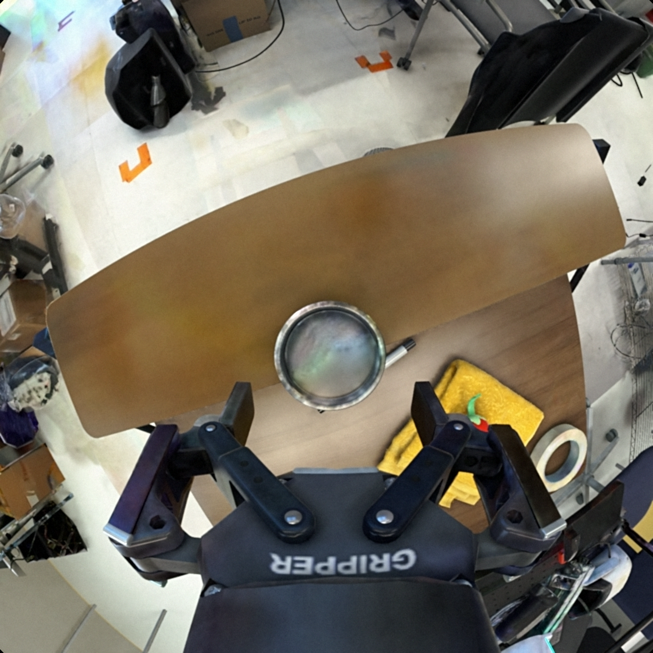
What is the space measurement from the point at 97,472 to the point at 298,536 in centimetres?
166.3

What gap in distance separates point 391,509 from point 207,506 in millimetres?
432

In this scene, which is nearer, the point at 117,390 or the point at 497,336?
the point at 117,390

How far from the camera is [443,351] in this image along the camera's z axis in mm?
373

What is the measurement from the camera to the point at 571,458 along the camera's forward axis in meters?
0.384

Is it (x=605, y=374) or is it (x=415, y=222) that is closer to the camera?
(x=415, y=222)

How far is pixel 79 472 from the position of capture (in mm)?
1136

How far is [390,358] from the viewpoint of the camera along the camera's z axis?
36.3cm

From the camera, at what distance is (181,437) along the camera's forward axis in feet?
0.384

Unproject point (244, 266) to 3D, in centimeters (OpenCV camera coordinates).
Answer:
(-6.4, -4.7, 23.6)

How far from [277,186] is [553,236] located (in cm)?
25.0

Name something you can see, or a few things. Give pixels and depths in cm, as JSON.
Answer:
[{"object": "draped chair", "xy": [562, 64], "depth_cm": 42.9}, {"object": "dark handheld controller", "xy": [538, 595], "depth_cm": 31.7}]

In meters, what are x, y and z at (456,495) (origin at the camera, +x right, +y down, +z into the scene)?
(0.187, 0.243, 0.384)

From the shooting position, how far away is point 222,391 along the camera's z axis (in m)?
0.245

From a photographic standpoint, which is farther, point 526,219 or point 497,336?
point 497,336

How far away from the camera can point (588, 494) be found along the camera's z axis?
3.470 ft

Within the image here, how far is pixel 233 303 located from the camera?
0.784ft

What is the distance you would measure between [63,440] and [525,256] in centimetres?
183.6
